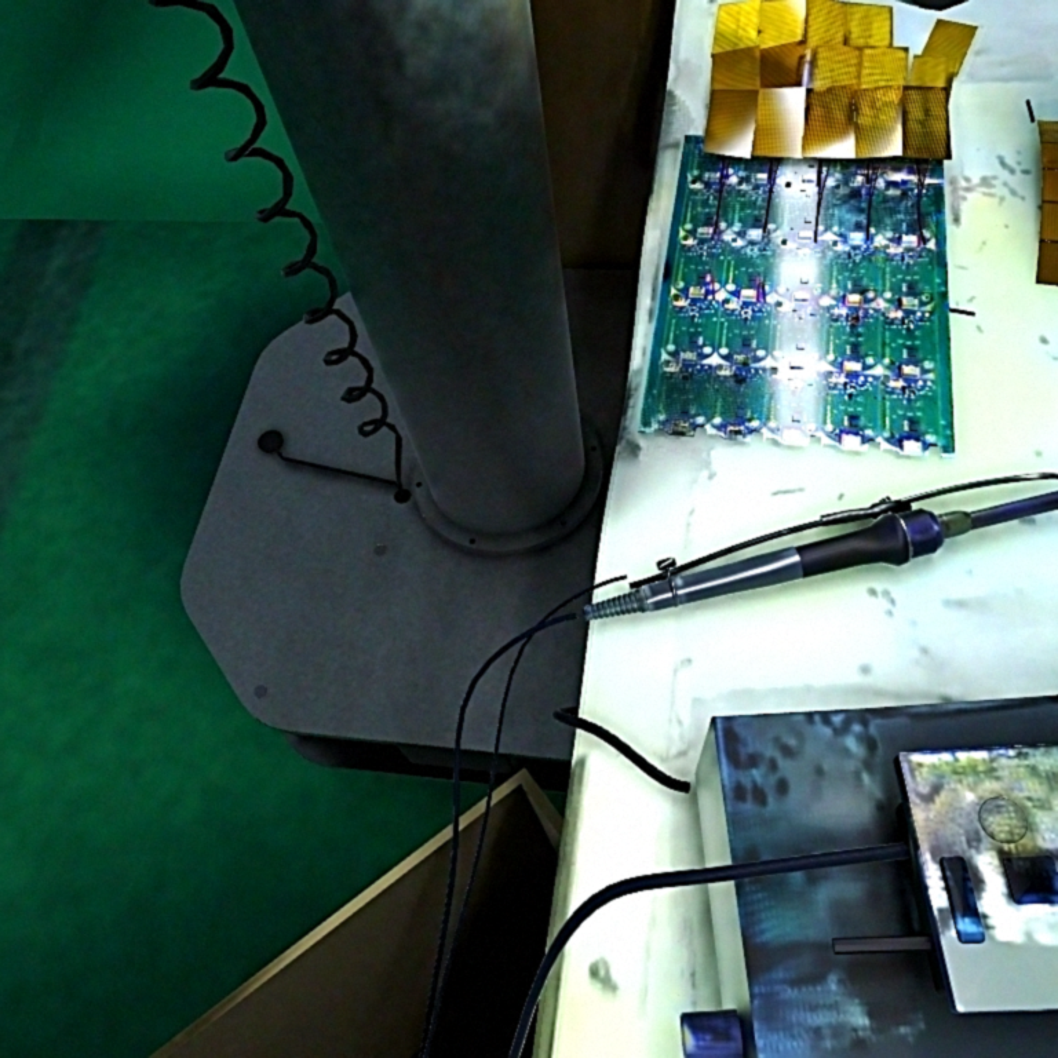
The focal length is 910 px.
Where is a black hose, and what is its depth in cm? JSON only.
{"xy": [865, 853], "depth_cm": 24.7}
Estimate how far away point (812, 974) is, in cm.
25.2
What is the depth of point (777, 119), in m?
0.52
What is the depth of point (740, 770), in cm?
28.1
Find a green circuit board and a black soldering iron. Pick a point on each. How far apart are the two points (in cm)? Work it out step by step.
Green circuit board: pixel (922, 358), depth ≈ 43.4 cm
Black soldering iron: pixel (891, 540), depth ≈ 37.1 cm
Gap across the image ≈ 9.5 cm
Depth gap = 43.4 - 37.1 = 6.3 cm
Total distance = √(gap across the image² + depth gap²) = √(9.5² + 6.3²) = 11.4 cm
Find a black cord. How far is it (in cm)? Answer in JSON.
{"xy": [424, 1035], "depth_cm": 42.0}
